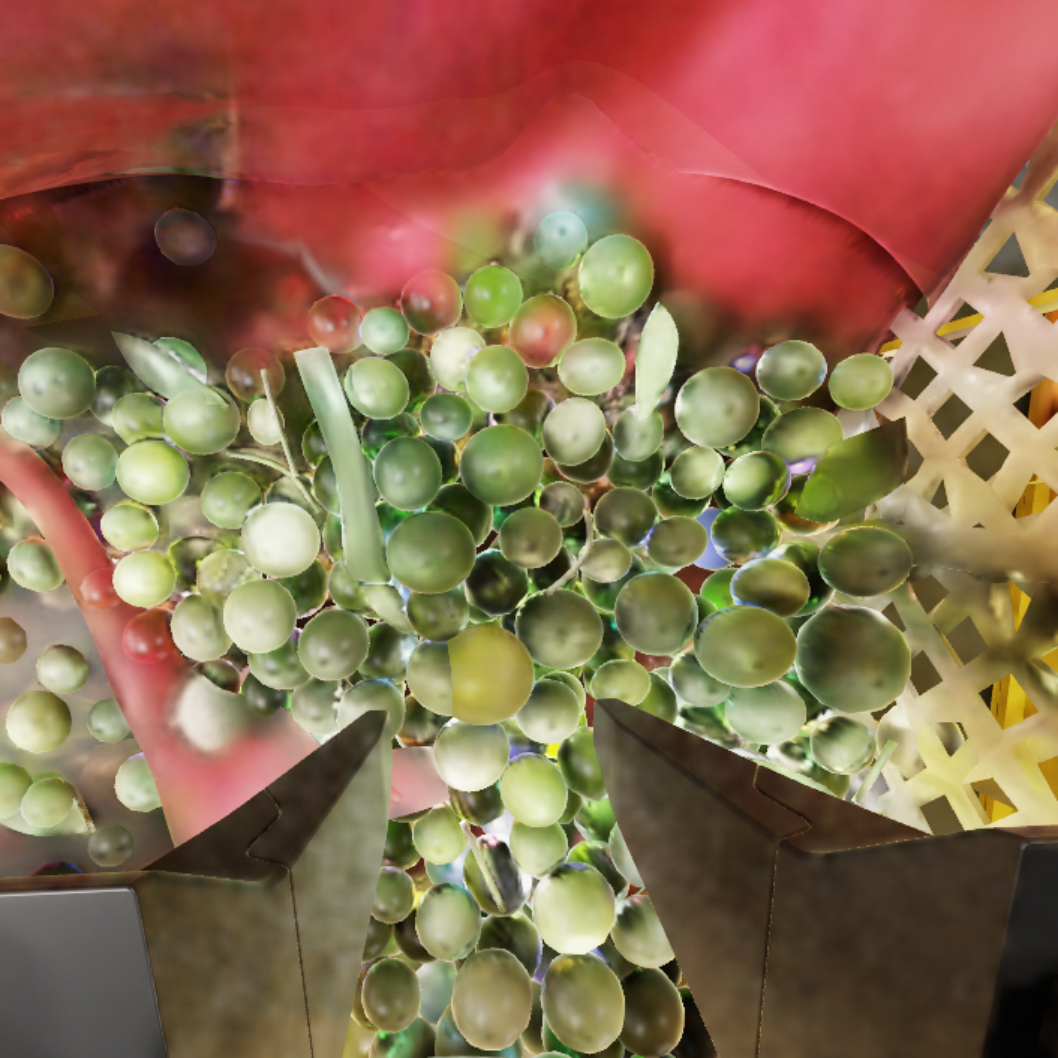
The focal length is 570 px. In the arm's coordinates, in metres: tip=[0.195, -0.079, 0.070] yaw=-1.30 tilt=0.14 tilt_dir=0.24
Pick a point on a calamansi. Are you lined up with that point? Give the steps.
Calamansi: at (466, 766)
Spot straight below the gripper: (479, 675)
Error right in the image ≈ -0.004 m
Error up in the image ≈ -0.026 m
Image right, in the arm's axes = (cos(yaw), sin(yaw)) = (cos(-1.30), sin(-1.30)) = (0.267, -0.964)
Image up, in the arm's axes = (-sin(yaw), cos(yaw)) = (0.964, 0.267)
Move = error right × image right + error up × image up = -0.004 × (0.267, -0.964) + (-0.026) × (0.964, 0.267) = (-0.026, -0.003) m
New position = tip + move = (0.195, -0.079) + (-0.026, -0.003) = (0.169, -0.082) m
Length of the move = √((-0.026)² + (-0.003)²) = 0.026 m
Lined up (within 0.02 m)? 0.026 ≥ 0.02, so no
